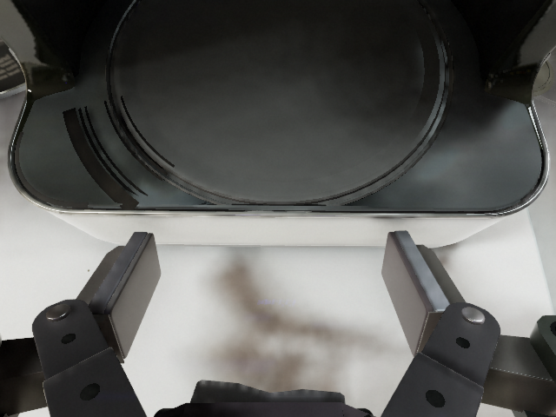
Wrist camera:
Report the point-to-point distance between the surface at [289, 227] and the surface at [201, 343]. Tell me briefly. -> Close to 6.7 centimetres.
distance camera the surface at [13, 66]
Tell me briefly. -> It's 17.7 centimetres away.
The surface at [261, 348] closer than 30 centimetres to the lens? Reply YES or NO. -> YES
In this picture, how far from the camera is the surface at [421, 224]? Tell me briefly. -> It's roughly 11.9 centimetres from the lens.
